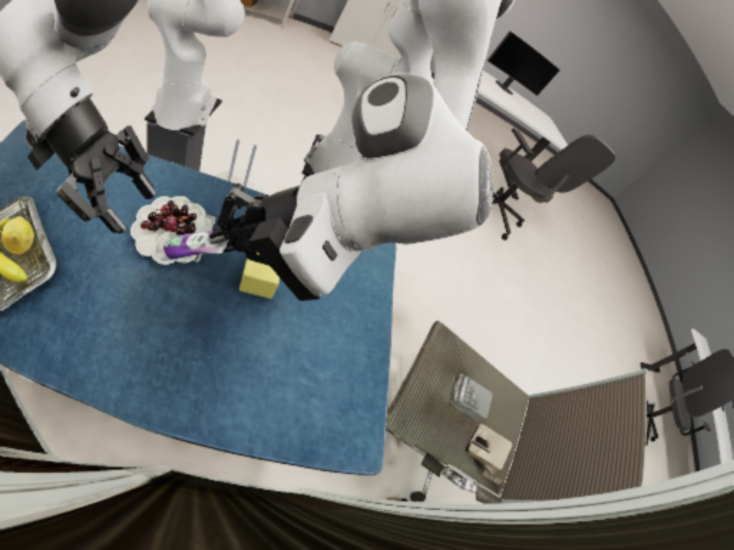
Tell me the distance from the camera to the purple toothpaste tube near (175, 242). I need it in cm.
about 44.9 cm
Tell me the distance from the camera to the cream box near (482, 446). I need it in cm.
about 100.7 cm
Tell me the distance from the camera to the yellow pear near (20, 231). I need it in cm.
about 42.6 cm
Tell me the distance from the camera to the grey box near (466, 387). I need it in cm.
about 109.5 cm
